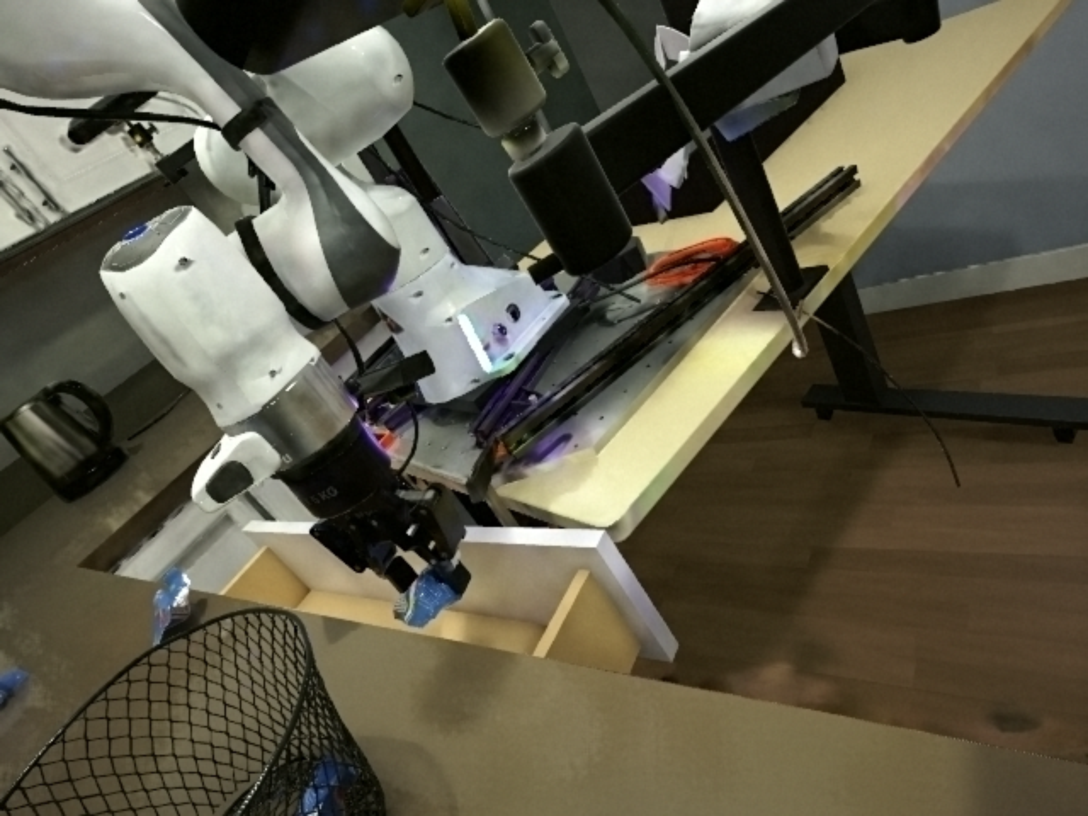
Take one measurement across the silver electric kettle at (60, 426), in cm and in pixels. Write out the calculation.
True span ~ 16.9 cm
Opposite edges: (36, 394), (91, 468)
Apparent span = sqrt((91 - 36)**2 + (468 - 394)**2) = 92 px
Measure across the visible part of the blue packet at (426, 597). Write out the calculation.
True span ~ 4.7 cm
Opposite edges: (403, 623), (443, 581)
Apparent span = sqrt((443 - 403)**2 + (623 - 581)**2) = 58 px
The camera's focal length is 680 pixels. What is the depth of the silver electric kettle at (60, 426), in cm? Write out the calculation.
Distance from the camera = focal length * true span / apparent span = 680 * 16.9 / 92 = 124.9 cm
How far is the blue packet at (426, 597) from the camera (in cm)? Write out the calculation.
Distance from the camera = focal length * true span / apparent span = 680 * 4.7 / 58 = 55.1 cm
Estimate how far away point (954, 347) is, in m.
1.86
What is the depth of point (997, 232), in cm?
186.2
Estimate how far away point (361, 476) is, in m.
0.50
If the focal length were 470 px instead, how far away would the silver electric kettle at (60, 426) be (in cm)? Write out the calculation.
Distance from the camera = focal length * true span / apparent span = 470 * 16.9 / 92 = 86.3 cm
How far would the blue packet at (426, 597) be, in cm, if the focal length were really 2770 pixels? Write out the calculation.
Distance from the camera = focal length * true span / apparent span = 2770 * 4.7 / 58 = 224.5 cm
